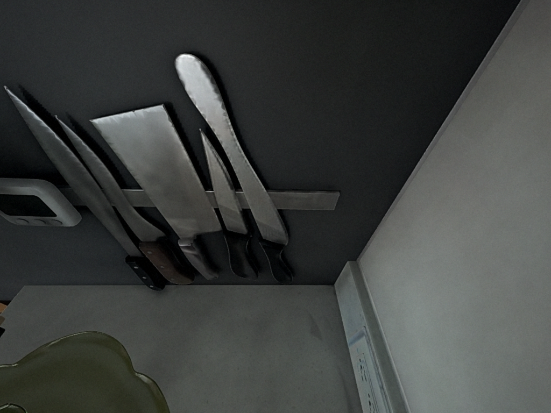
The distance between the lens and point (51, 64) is 15.8 centimeters.
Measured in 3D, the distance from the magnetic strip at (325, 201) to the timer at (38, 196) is 31.2 centimeters.
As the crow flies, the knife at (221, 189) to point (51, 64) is 16.1 centimeters.
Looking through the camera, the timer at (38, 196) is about 21.6 centimeters away.
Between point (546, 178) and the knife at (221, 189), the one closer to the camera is point (546, 178).
